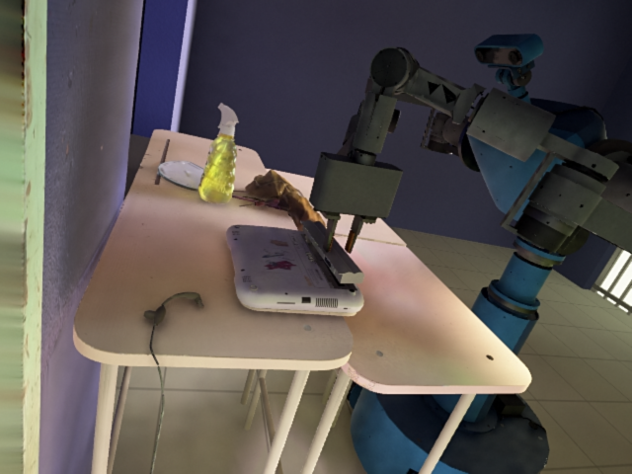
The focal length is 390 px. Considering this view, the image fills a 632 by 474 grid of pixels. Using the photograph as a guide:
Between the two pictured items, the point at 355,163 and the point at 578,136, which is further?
the point at 578,136

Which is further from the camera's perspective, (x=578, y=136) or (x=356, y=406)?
(x=356, y=406)

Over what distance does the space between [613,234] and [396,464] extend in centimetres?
84.9

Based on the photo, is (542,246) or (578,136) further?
(578,136)

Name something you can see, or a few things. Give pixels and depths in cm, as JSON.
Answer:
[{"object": "yellow spray bottle", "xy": [211, 182], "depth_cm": 90.2}, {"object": "grey laptop battery", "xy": [351, 271], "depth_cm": 62.9}, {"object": "white round board", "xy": [183, 178], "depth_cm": 101.3}]

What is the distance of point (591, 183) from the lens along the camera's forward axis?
1.689 feet

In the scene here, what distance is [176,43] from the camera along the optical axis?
1.769 m

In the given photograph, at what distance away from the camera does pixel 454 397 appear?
1.155 meters

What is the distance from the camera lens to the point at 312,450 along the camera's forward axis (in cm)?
74.8

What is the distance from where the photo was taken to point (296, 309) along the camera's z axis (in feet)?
1.972

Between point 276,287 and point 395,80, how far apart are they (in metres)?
0.352

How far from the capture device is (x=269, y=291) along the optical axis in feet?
1.922

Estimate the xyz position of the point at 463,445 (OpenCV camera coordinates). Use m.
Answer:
(0.406, 0.574, 1.082)

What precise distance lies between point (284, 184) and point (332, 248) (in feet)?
1.410

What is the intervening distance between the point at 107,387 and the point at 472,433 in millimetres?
1009

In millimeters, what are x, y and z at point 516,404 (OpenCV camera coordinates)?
(638, 531, 1248)

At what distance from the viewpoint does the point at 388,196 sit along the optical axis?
649 millimetres

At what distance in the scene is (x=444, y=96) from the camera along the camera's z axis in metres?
0.585
